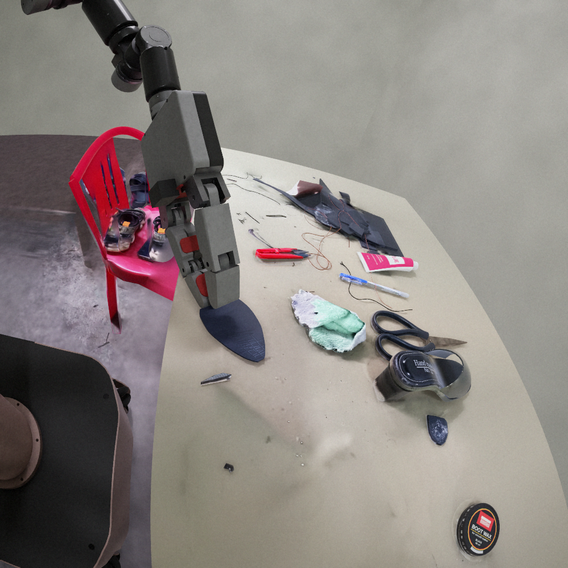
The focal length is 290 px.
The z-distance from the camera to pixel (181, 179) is 31 cm.
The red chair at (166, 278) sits 71 cm from the camera.
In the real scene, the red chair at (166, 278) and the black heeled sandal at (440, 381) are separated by 65 cm, point to point.
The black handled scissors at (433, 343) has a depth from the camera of 45 cm.
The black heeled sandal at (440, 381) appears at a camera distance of 37 cm.
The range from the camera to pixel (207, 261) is 32 cm.
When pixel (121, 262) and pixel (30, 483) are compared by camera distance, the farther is pixel (121, 262).
